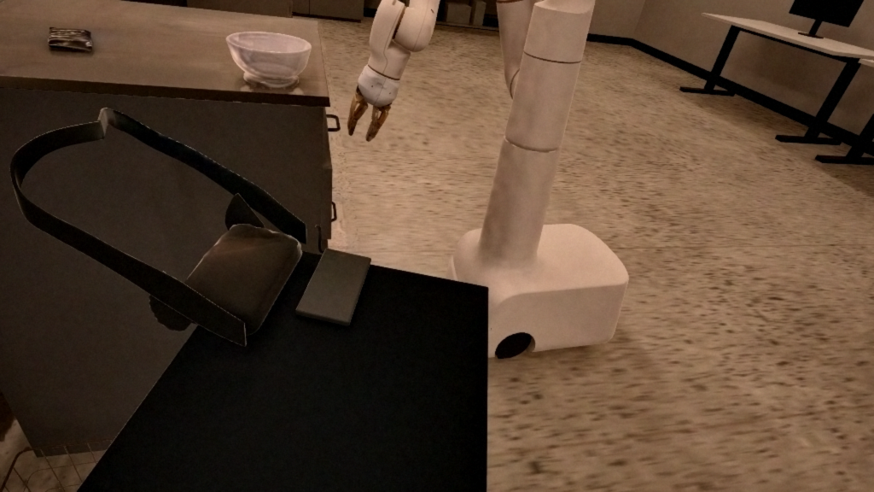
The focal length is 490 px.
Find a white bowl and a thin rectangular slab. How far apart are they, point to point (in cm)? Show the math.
White bowl: pixel (266, 64), depth ≈ 74.8 cm
Thin rectangular slab: pixel (339, 270), depth ≈ 71.3 cm
Gap in the image plane ≈ 33.5 cm
Depth gap = 74.8 − 71.3 = 3.5 cm
Straight-line distance = √(gap in the image plane² + depth gap²) = √(33.5² + 3.5²) = 33.7 cm
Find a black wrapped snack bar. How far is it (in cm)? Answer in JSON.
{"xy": [55, 38], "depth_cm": 79.6}
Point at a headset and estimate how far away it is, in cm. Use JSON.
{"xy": [250, 288], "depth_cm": 59.0}
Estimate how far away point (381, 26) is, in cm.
102.6
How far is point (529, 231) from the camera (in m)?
1.366
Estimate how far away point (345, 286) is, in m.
0.684
